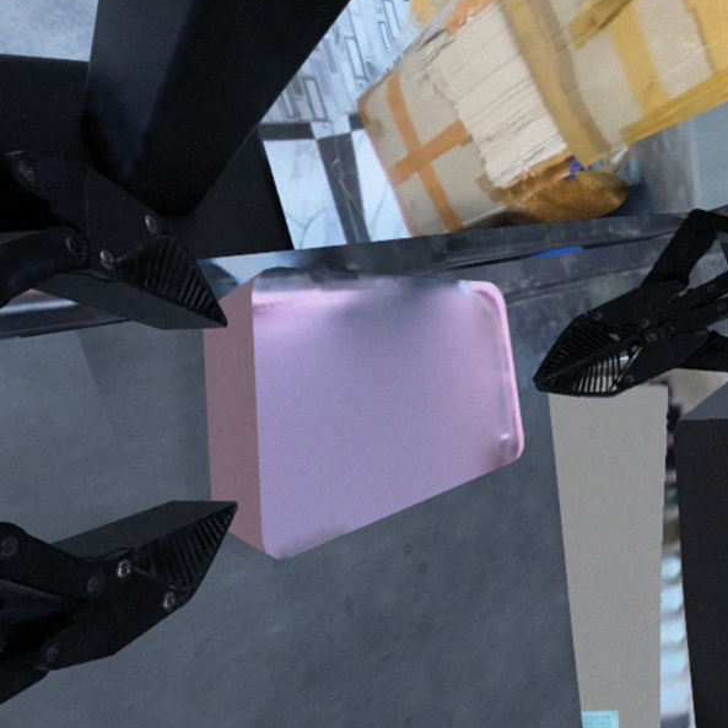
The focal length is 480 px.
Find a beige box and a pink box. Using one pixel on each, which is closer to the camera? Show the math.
Beige box: pixel (603, 457), depth ≈ 39.6 cm
Pink box: pixel (226, 340), depth ≈ 22.1 cm
Compare the depths: 22.1 < 39.6
Closer: pink box
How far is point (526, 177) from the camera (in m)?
1.113
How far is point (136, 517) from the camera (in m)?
0.161
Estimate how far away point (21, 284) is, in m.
0.094
